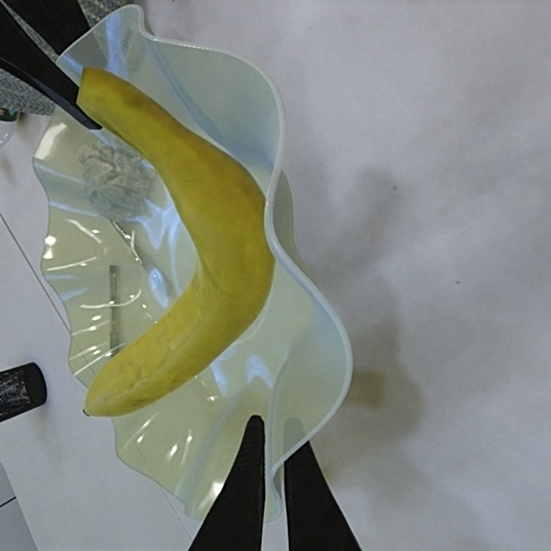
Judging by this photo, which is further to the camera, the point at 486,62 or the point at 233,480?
the point at 486,62

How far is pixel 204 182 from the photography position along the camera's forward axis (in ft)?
0.297

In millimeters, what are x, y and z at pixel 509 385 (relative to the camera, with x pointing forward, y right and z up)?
(155, 126, -59)

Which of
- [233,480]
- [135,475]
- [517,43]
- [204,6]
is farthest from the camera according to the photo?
[135,475]

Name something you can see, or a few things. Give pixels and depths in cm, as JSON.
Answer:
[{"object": "yellow banana", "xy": [199, 196], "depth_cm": 9.2}, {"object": "black mesh pen holder", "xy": [34, 372], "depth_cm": 49.5}]

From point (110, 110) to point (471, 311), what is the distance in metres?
0.185

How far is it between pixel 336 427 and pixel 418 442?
0.055 m

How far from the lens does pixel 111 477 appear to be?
0.412m

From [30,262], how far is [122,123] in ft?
1.774

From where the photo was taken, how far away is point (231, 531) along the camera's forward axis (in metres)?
0.064

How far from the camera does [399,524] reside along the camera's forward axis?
0.196 metres

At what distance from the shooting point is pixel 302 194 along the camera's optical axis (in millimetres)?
205

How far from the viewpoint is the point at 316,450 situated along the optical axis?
0.225m

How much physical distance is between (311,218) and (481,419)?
0.519 feet

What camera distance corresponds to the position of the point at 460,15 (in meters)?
0.147

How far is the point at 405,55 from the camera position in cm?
16.2

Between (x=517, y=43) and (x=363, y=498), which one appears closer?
(x=517, y=43)

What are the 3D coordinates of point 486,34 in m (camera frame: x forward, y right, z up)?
(0.143, 0.105, 0.120)
